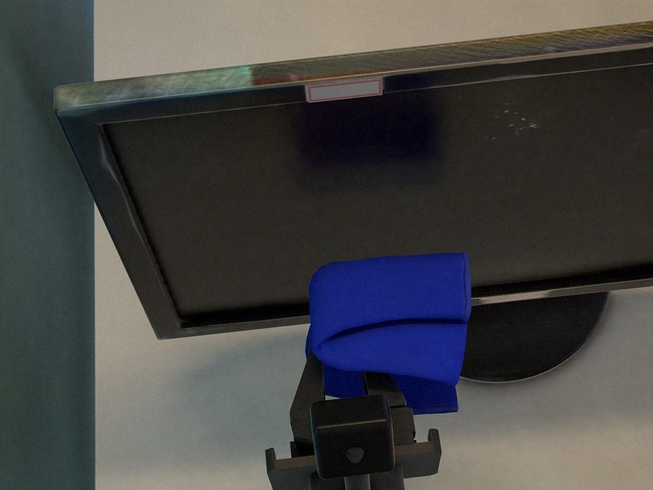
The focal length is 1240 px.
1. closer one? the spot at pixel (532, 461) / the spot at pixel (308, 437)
spot at pixel (308, 437)
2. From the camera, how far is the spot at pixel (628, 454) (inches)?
40.9
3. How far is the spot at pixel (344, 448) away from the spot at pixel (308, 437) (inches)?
2.9
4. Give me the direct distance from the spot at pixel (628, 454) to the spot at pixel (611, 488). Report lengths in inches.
1.3
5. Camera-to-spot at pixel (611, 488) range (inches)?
40.6
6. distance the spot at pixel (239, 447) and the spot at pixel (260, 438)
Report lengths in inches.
0.8
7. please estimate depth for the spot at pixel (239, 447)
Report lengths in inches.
41.4
